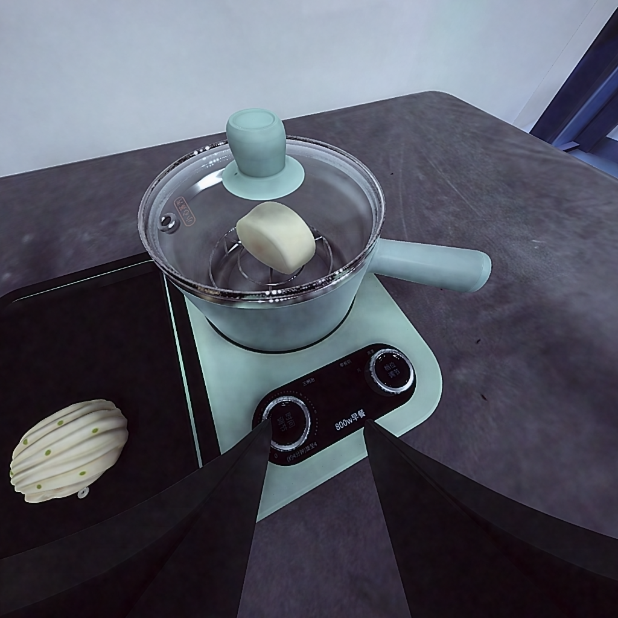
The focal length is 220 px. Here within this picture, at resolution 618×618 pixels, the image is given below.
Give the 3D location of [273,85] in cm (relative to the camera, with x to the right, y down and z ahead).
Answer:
(-7.4, -47.2, 46.0)

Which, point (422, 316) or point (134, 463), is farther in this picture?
point (422, 316)

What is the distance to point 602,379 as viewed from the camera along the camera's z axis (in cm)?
23.5

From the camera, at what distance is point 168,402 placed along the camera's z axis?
0.567ft

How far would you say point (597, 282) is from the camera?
11.74 inches

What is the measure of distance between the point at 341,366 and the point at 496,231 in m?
0.35

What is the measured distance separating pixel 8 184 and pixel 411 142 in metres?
0.76

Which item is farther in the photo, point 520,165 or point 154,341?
point 520,165

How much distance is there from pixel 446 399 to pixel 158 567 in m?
0.26

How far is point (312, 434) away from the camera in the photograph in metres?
0.16

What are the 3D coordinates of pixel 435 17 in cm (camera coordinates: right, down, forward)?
(28.4, -65.5, 49.0)

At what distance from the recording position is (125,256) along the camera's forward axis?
305 mm

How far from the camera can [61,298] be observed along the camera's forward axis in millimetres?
216

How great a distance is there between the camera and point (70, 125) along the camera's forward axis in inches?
15.05

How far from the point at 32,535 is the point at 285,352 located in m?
0.19

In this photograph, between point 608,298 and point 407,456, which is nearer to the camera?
point 407,456

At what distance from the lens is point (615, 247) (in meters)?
0.33
